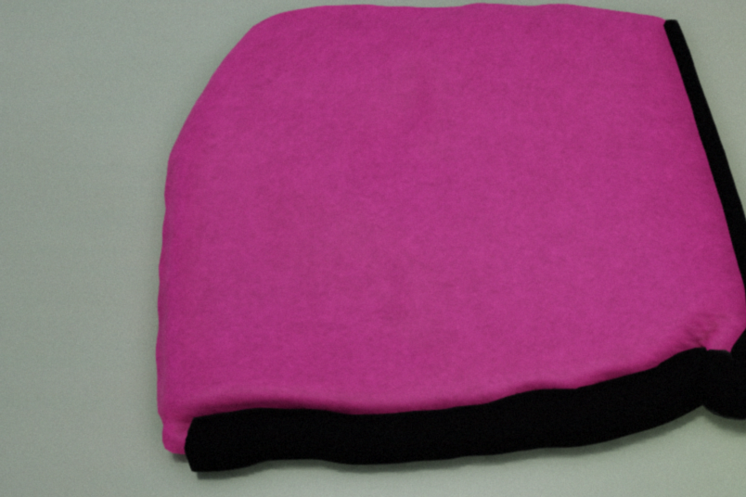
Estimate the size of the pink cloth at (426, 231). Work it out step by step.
Actual size: about 16.9 cm
Endpoints: (162, 243), (745, 218)
Size in pixels = sqrt((745 - 162)^2 + (243 - 218)^2) = 584 px
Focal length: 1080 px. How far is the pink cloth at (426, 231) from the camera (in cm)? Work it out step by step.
Depth = focal length * actual size / size in pixels = 1080 * 16.9 / 584 = 31.3 cm
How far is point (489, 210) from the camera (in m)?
0.31
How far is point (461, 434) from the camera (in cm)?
27.4
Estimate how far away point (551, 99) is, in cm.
33.7
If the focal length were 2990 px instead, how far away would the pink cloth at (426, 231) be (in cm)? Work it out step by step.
Depth = focal length * actual size / size in pixels = 2990 * 16.9 / 584 = 86.5 cm
